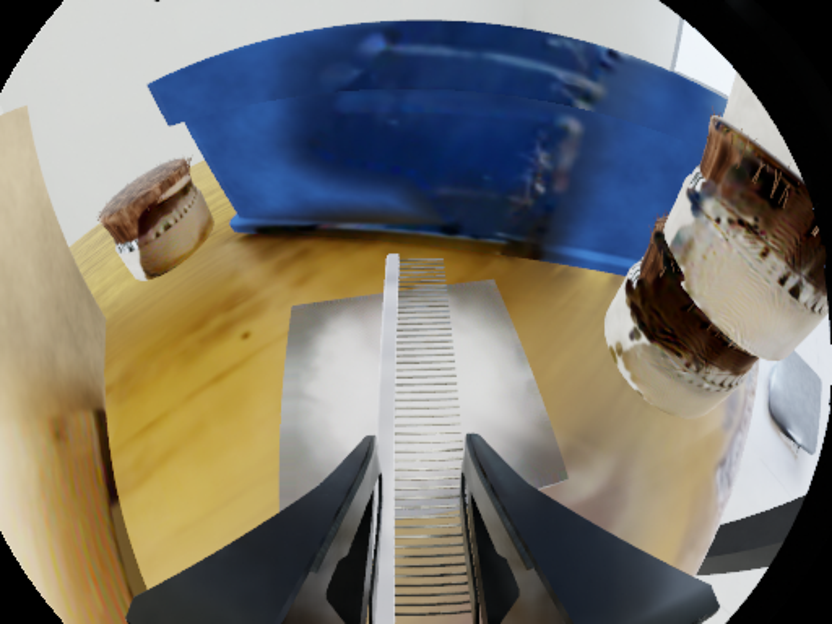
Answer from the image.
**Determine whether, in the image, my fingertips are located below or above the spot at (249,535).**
above

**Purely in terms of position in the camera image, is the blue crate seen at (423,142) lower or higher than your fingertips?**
higher

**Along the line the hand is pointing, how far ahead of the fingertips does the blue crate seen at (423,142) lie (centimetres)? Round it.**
10 centimetres

